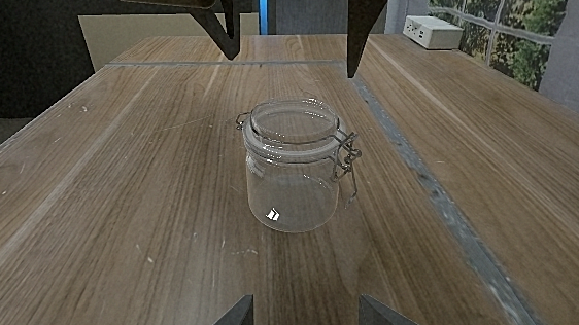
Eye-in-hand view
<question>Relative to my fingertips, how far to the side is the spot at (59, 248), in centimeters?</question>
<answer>Left by 17.8 cm.</answer>
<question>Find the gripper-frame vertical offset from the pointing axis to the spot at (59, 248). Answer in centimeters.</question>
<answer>Down by 4.5 cm.</answer>
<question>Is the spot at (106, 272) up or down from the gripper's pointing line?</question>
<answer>Down.</answer>
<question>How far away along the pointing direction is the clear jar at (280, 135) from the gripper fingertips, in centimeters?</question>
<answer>11.2 cm.</answer>
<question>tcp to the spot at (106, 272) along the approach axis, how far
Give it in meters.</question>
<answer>0.112 m.</answer>
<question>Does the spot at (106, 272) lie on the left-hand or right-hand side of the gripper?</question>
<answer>Left.</answer>
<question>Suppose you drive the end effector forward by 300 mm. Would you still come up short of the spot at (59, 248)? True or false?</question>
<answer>False.</answer>
